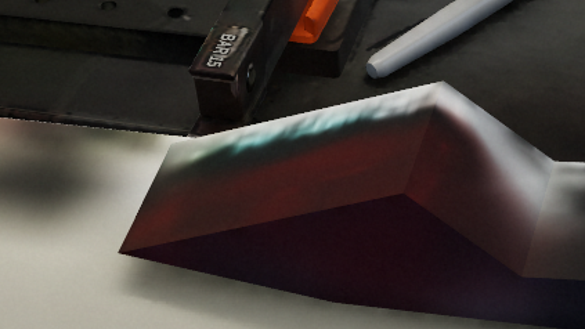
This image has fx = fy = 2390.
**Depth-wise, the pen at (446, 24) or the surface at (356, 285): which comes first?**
the surface at (356, 285)

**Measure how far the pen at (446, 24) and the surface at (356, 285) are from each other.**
60.2 cm

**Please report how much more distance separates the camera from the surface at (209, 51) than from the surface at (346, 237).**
53.0 cm

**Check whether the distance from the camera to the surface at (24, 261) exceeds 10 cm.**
yes

